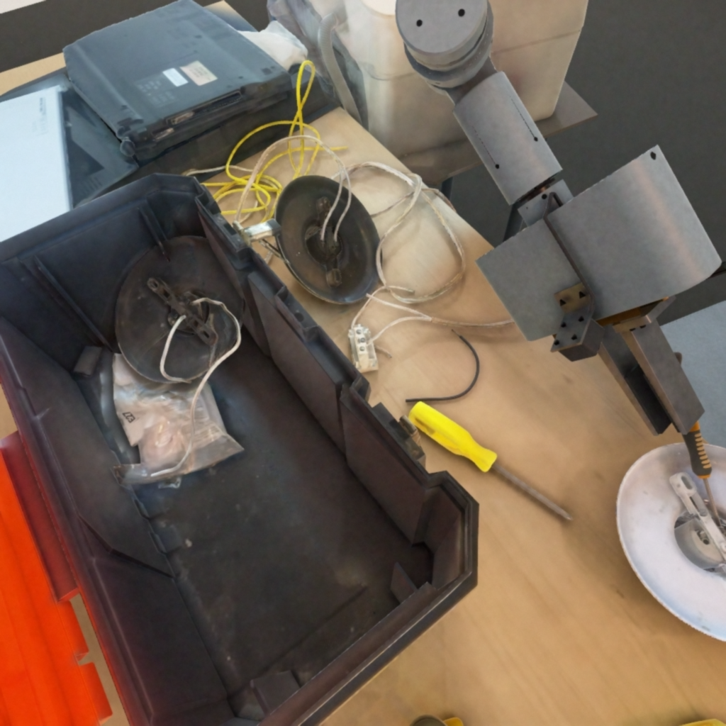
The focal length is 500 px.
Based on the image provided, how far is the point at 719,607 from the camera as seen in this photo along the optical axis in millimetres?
346

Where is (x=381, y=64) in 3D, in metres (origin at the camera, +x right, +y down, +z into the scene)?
(0.024, -0.399, 0.666)

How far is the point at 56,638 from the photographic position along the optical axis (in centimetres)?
27.2

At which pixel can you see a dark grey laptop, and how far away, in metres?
(186,69), 0.666 metres

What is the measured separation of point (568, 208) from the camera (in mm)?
324

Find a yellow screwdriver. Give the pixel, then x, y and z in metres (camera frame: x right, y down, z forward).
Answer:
[449,434], at (0.077, 0.063, 0.442)

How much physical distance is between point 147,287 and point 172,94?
29.9cm

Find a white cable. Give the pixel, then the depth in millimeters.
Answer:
(369, 164), 649 millimeters

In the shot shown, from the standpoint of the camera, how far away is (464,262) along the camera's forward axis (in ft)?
1.826

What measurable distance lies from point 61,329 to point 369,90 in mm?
519

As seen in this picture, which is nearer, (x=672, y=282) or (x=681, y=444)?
(x=672, y=282)

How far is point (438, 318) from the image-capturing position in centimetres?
51.9

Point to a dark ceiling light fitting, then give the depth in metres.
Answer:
(343, 269), 0.548 metres

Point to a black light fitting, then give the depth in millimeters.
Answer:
(174, 341), 479 millimeters

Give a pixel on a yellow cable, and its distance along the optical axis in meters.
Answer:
(242,181), 0.625 meters

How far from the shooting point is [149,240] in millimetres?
485

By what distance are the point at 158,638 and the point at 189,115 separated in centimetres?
57.7

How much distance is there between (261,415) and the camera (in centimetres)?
48.1

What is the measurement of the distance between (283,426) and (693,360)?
0.851 m

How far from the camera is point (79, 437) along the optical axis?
1.292 feet

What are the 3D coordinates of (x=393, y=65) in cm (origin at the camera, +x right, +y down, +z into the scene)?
(4.0, -39.9, 66.7)

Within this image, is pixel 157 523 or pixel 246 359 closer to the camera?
pixel 157 523

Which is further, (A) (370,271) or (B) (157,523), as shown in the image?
(A) (370,271)
